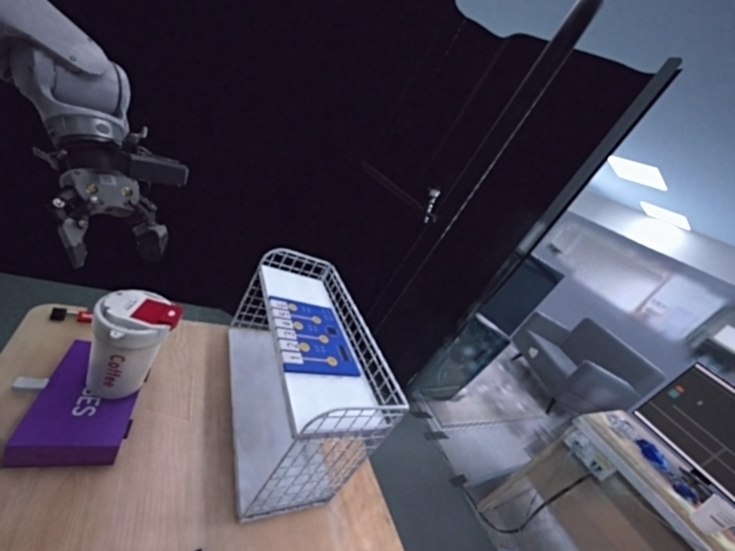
Of the tumbler cup near <117, 370> and point <243, 469>, nearest the camera position is the tumbler cup near <117, 370>.
The actual distance between the purple case near <61, 439> and the circuit board near <324, 351> is close to 34.6 centimeters.
distance from the tumbler cup near <117, 370> to point <245, 358> is roughly 27.0 centimeters
Measured point to point, point <55, 165> and point <95, 461> are 39.6 centimeters apart.
Point <453, 356> appears at a camera distance of 192.5 centimeters.
The front-to-back separation from point <95, 461> back to point <245, 358> is 26.6 centimeters.
